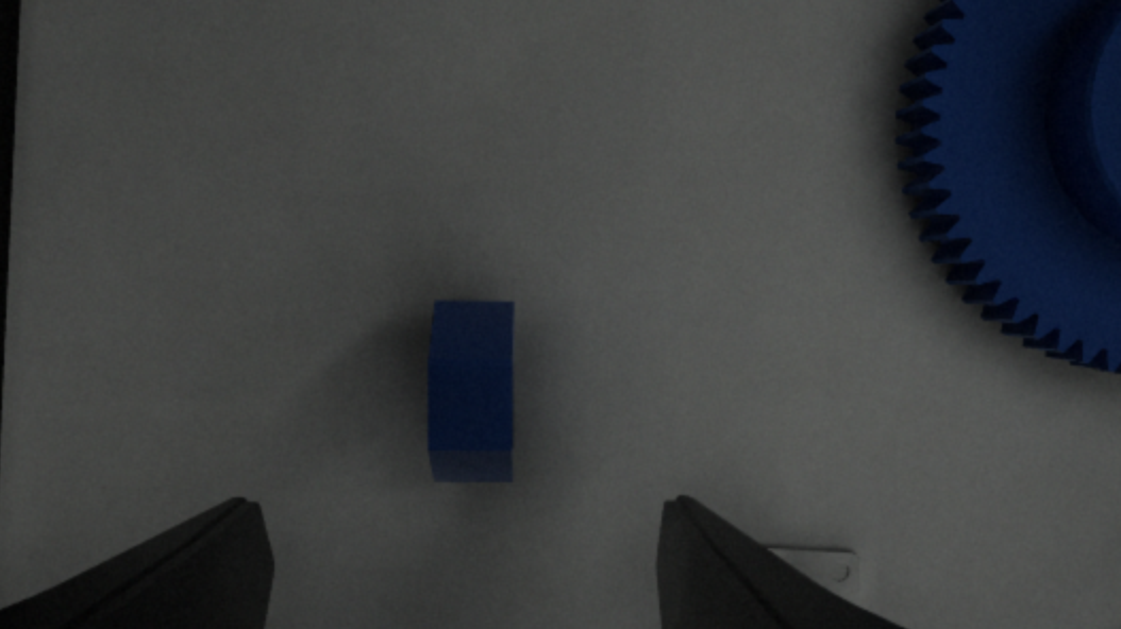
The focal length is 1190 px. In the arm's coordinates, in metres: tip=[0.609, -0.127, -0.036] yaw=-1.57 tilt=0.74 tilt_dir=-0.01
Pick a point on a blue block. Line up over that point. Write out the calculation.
Blue block: pixel (483, 389)
Going straight down, the gripper lands at: (472, 476)
Error right in the image ~ 0.002 m
Error up in the image ~ 0.014 m
Image right, in the arm's axes = (cos(yaw), sin(yaw)) = (cos(-1.57), sin(-1.57)) = (0.001, -1.000)
Image up, in the arm's axes = (-sin(yaw), cos(yaw)) = (1.000, 0.001)
Move = error right * image right + error up * image up = 0.002 * (0.001, -1.000) + 0.014 * (1.000, 0.001) = (0.014, -0.002) m
Target = tip + move = (0.609, -0.127) + (0.014, -0.002) = (0.623, -0.129) m
Length of the move = sqrt(0.014**2 + (-0.002)**2) = 0.014 m
Already lined up (within 0.02 m)? 0.014 < 0.02, so yes
